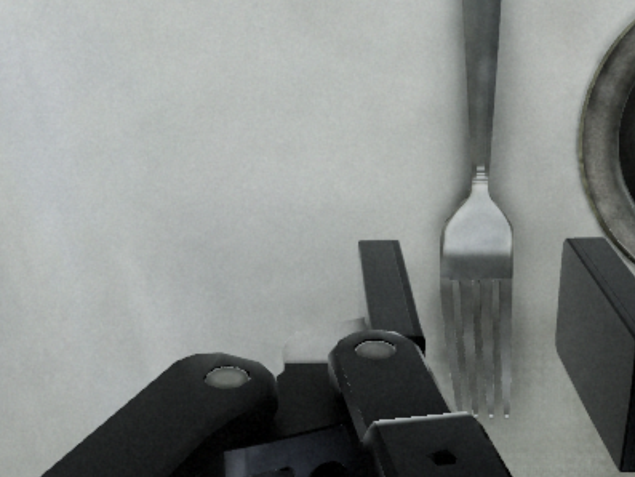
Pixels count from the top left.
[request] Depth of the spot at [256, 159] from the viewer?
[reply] 14.1 inches
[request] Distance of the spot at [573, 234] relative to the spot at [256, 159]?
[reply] 4.5 inches
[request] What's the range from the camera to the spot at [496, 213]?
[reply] 13.9 inches
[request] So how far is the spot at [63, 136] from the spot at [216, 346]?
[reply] 3.6 inches
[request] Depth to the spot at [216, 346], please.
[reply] 14.3 inches
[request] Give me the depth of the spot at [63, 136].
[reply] 13.6 inches
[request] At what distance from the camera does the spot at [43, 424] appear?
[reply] 12.9 inches
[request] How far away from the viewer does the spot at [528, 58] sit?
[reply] 13.9 inches
